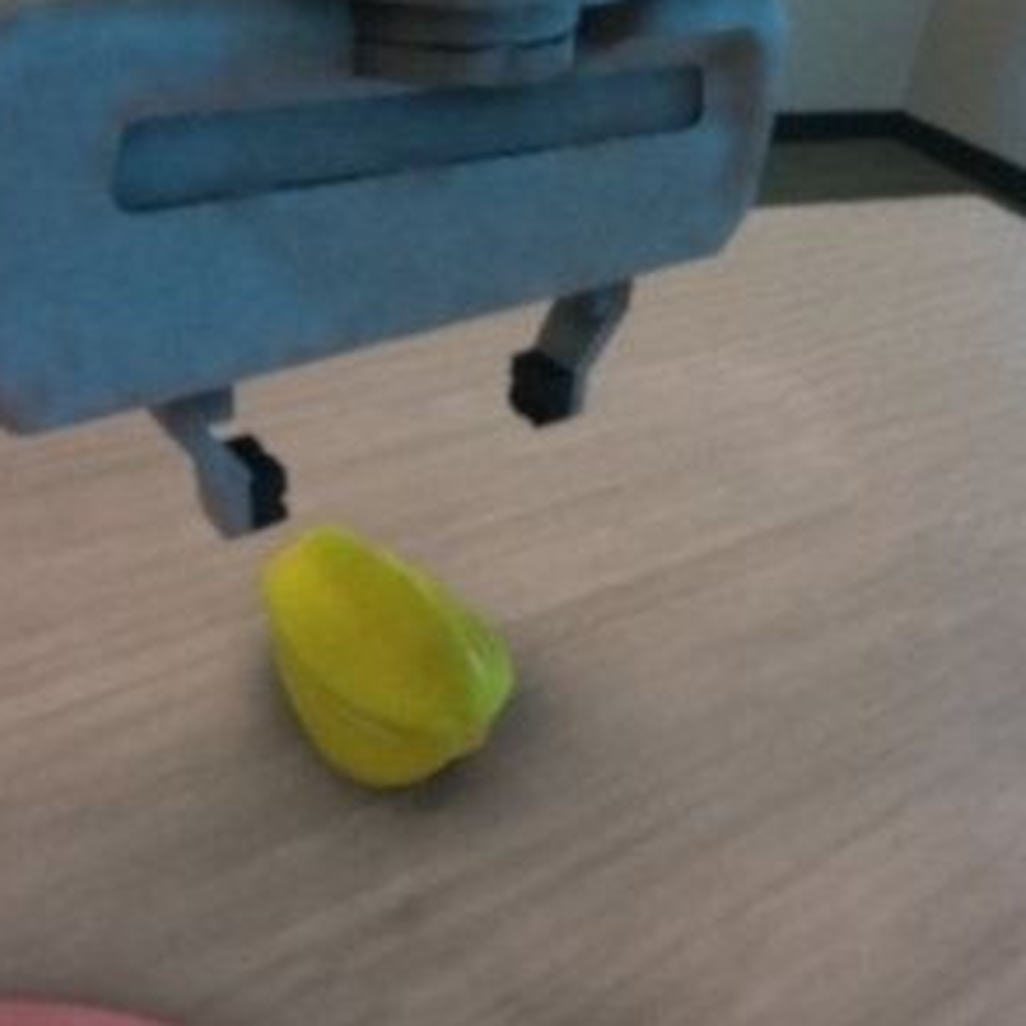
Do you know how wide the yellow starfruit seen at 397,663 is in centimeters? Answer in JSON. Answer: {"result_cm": 6.0}
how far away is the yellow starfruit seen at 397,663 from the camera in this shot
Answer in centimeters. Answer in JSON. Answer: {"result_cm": 29.5}
